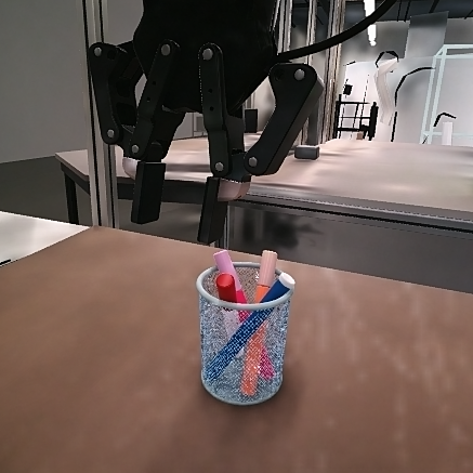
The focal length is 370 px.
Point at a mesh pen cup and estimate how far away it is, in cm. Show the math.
Pixel: (228, 392)
Endpoints: (200, 331), (285, 343)
Size in the image = √((285 − 200)² + (343 − 331)²) = 86 px
Real size ≈ 7.9 cm
Depth = focal length × real size / size in the image = 370 × 7.9 / 86 = 34.0 cm
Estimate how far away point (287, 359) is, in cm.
40.1
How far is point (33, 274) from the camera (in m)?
0.58
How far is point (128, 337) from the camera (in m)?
0.43
